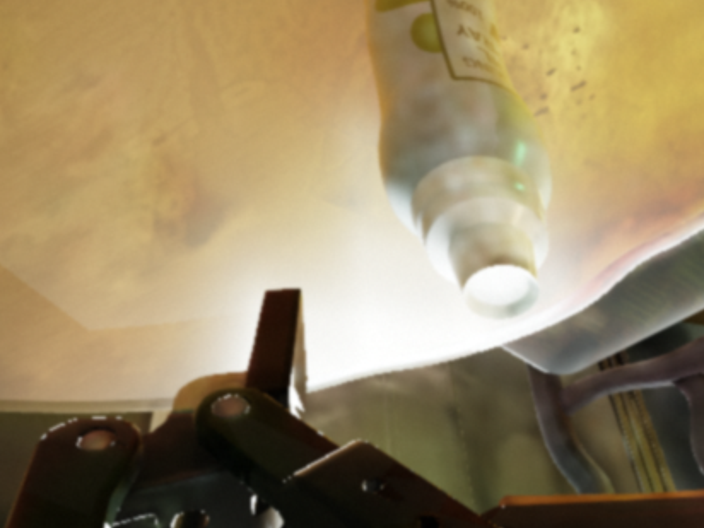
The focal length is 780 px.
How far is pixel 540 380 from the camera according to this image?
1.065 metres

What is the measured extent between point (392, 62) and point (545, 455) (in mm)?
1192

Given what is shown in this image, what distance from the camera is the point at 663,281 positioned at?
89.1 centimetres

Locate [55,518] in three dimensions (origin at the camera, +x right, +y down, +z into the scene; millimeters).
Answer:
(-35, 30, 93)

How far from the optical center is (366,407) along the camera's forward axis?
131.2cm

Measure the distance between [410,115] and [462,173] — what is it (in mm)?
29

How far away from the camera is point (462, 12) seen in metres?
0.271

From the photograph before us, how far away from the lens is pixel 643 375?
100.0cm

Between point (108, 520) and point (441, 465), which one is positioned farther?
point (441, 465)

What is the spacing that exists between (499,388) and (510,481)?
0.612 feet

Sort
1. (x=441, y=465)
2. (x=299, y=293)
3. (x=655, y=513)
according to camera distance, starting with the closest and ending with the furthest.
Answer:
(x=655, y=513) < (x=299, y=293) < (x=441, y=465)

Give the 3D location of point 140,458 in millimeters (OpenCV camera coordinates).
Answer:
(-29, 26, 107)

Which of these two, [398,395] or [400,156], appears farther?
[398,395]

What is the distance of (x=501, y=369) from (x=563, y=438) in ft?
1.483

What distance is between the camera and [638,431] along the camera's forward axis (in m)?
1.423

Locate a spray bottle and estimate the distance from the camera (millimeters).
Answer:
[424, 36], 258 millimeters

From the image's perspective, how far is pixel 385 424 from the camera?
129.8cm

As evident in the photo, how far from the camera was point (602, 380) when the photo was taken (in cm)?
102.7
